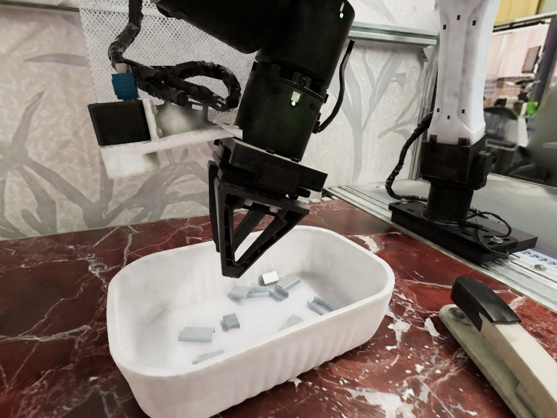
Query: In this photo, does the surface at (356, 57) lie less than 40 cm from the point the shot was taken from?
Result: No.
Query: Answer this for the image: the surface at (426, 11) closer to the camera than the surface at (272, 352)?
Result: No.
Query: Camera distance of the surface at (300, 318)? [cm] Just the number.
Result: 31.1
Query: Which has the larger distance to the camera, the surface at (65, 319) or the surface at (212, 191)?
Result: surface at (65, 319)
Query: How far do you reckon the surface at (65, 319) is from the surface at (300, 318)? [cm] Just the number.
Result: 24.4
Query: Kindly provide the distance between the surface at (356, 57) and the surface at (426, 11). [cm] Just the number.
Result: 21.9
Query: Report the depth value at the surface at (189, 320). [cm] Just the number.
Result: 31.5
